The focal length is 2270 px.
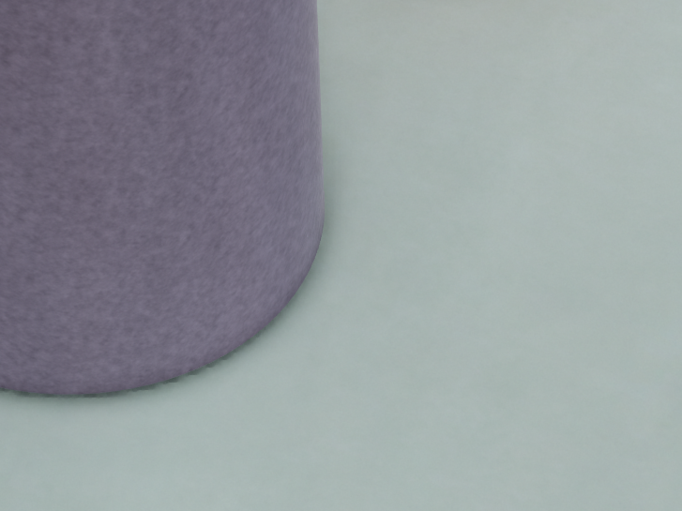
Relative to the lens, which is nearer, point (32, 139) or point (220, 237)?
point (32, 139)

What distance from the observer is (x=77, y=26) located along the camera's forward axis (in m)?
0.310

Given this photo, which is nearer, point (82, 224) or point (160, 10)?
point (160, 10)

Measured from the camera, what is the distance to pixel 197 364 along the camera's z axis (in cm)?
36.5

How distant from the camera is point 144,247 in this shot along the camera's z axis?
342mm

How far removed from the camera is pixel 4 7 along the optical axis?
0.308 metres

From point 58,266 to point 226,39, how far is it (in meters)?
0.045

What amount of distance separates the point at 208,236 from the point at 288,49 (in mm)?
32

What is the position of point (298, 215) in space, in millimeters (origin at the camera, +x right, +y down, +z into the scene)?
(-7, -7, 367)

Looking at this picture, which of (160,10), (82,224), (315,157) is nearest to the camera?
(160,10)

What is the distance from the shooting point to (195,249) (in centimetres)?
34.7

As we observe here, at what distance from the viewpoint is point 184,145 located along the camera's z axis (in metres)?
0.332

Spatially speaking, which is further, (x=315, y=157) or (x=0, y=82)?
(x=315, y=157)

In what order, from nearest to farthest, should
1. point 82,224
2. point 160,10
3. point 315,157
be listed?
1. point 160,10
2. point 82,224
3. point 315,157

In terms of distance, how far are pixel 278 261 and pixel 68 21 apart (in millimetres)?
71

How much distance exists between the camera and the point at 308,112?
0.357m

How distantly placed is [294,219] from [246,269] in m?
0.013

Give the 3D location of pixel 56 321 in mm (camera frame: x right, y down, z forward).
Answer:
(-44, 10, 349)

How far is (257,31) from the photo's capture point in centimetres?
32.8

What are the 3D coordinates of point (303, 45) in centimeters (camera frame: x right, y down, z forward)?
(-0.6, -3.2, 34.6)

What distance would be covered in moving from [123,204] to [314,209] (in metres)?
0.050

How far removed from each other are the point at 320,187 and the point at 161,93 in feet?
0.202

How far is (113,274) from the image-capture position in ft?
1.127
